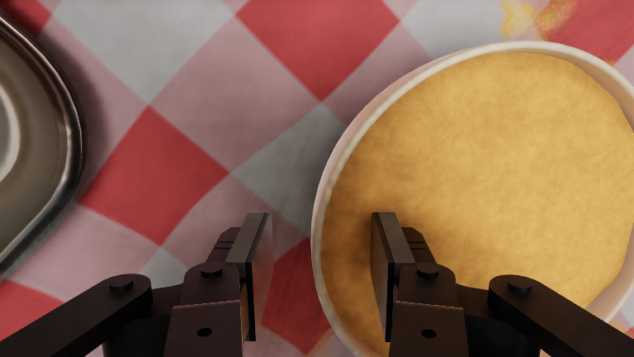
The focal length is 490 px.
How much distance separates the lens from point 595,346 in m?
0.09

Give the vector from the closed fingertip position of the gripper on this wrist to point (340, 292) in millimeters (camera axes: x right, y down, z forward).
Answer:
(6, 15, 9)

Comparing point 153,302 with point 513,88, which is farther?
point 513,88

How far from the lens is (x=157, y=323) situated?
0.10 m

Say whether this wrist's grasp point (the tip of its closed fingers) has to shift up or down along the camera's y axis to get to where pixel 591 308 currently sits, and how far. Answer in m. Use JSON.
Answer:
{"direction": "down", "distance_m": 0.026}

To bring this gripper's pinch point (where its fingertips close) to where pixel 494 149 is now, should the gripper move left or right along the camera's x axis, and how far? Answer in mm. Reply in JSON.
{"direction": "right", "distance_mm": 54}

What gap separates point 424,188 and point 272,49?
0.07m

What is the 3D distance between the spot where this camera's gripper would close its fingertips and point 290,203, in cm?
4.7

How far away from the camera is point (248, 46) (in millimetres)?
173

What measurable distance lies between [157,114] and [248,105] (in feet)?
0.11

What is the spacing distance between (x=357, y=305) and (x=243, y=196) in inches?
2.39

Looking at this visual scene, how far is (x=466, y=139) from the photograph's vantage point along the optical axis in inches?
6.02

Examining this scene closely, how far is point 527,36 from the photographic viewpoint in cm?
19.4

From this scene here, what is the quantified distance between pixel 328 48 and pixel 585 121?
0.09m

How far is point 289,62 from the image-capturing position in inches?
7.00

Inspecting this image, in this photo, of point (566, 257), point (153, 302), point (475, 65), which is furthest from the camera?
point (566, 257)

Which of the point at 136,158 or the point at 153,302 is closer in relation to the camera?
the point at 153,302

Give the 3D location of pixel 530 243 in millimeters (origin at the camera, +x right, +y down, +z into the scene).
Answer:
(72, 22, 167)

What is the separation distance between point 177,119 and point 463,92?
0.321 feet

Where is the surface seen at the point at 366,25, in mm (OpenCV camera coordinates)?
(18, -56, 179)

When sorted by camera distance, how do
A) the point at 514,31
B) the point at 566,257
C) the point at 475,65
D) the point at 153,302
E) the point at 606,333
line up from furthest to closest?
the point at 514,31 → the point at 566,257 → the point at 475,65 → the point at 153,302 → the point at 606,333

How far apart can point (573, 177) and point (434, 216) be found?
1.99 inches

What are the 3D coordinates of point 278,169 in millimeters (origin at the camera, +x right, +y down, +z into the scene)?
(-15, -3, 189)

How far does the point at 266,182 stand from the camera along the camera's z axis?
190 mm

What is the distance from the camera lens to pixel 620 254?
6.96 inches

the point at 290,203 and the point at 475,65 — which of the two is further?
the point at 290,203

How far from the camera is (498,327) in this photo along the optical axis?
0.335 ft
